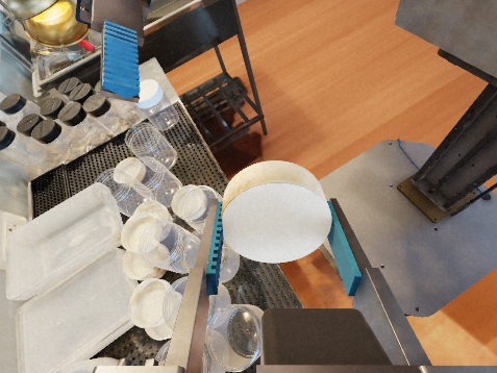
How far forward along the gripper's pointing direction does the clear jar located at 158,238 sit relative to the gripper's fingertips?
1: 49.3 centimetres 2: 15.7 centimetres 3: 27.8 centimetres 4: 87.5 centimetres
2
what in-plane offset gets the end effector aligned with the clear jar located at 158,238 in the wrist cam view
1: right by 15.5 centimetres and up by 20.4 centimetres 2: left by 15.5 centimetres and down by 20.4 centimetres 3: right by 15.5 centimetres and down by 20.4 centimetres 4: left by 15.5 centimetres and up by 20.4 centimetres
2
